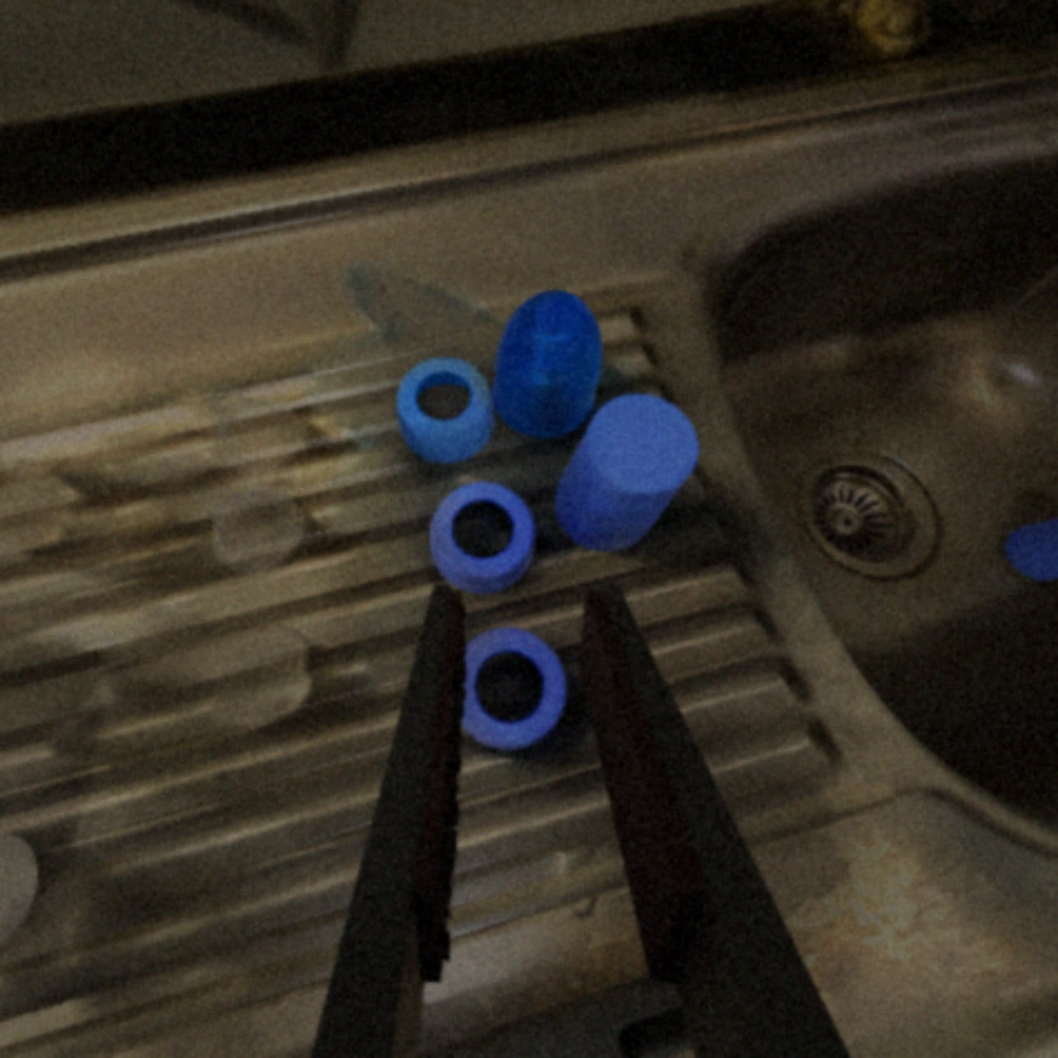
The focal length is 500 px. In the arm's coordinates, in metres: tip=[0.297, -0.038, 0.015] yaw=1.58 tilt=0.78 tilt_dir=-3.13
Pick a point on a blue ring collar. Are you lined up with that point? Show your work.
Blue ring collar: pixel (551, 664)
Going straight down, the gripper lands at: (506, 659)
Gap right in the picture ~ 0.016 m
Gap up in the picture ~ -0.003 m
Picture right, in the arm's axes = (cos(yaw), sin(yaw)) = (cos(1.58), sin(1.58)) = (-0.009, 1.000)
Picture up, in the arm's axes = (-sin(yaw), cos(yaw)) = (-1.000, -0.009)
Move = gap right * picture right + gap up * picture up = 0.016 * (-0.009, 1.000) + (-0.003) * (-1.000, -0.009) = (0.003, 0.016) m
Goal = tip + move = (0.297, -0.038) + (0.003, 0.016) = (0.300, -0.022) m
Distance to move = sqrt(0.003**2 + 0.016**2) = 0.016 m
Lined up (within 0.02 m)? 0.016 < 0.02, so yes
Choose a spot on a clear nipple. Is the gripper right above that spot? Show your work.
Clear nipple: pixel (259, 526)
Going straight down, the gripper lands at: (506, 659)
Gap right in the picture ~ -0.098 m
Gap up in the picture ~ 0.049 m
Picture right, in the arm's axes = (cos(yaw), sin(yaw)) = (cos(1.58), sin(1.58)) = (-0.009, 1.000)
Picture up, in the arm's axes = (-sin(yaw), cos(yaw)) = (-1.000, -0.009)
Move = gap right * picture right + gap up * picture up = -0.098 * (-0.009, 1.000) + 0.049 * (-1.000, -0.009) = (-0.048, -0.098) m
Goal = tip + move = (0.297, -0.038) + (-0.048, -0.098) = (0.249, -0.136) m
Distance to move = sqrt((-0.048)**2 + (-0.098)**2) = 0.109 m
Lined up (within 0.02 m)? 0.109 >= 0.02, so no
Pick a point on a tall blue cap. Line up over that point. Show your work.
Tall blue cap: pixel (620, 448)
Going straight down, the gripper lands at: (506, 659)
Gap right in the picture ~ 0.036 m
Gap up in the picture ~ 0.063 m
Picture right, in the arm's axes = (cos(yaw), sin(yaw)) = (cos(1.58), sin(1.58)) = (-0.009, 1.000)
Picture up, in the arm's axes = (-sin(yaw), cos(yaw)) = (-1.000, -0.009)
Move = gap right * picture right + gap up * picture up = 0.036 * (-0.009, 1.000) + 0.063 * (-1.000, -0.009) = (-0.063, 0.035) m
Goal = tip + move = (0.297, -0.038) + (-0.063, 0.035) = (0.234, -0.003) m
Distance to move = sqrt((-0.063)**2 + 0.035**2) = 0.072 m
Lined up before the move (within 0.02 m)? 0.072 >= 0.02, so no
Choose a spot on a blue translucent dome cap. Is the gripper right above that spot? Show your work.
Blue translucent dome cap: pixel (557, 328)
Going straight down, the gripper lands at: (506, 659)
Gap right in the picture ~ 0.018 m
Gap up in the picture ~ 0.116 m
Picture right, in the arm's axes = (cos(yaw), sin(yaw)) = (cos(1.58), sin(1.58)) = (-0.009, 1.000)
Picture up, in the arm's axes = (-sin(yaw), cos(yaw)) = (-1.000, -0.009)
Move = gap right * picture right + gap up * picture up = 0.018 * (-0.009, 1.000) + 0.116 * (-1.000, -0.009) = (-0.116, 0.017) m
Goal = tip + move = (0.297, -0.038) + (-0.116, 0.017) = (0.181, -0.021) m
Distance to move = sqrt((-0.116)**2 + 0.017**2) = 0.117 m
Lined up (within 0.02 m)? 0.117 >= 0.02, so no
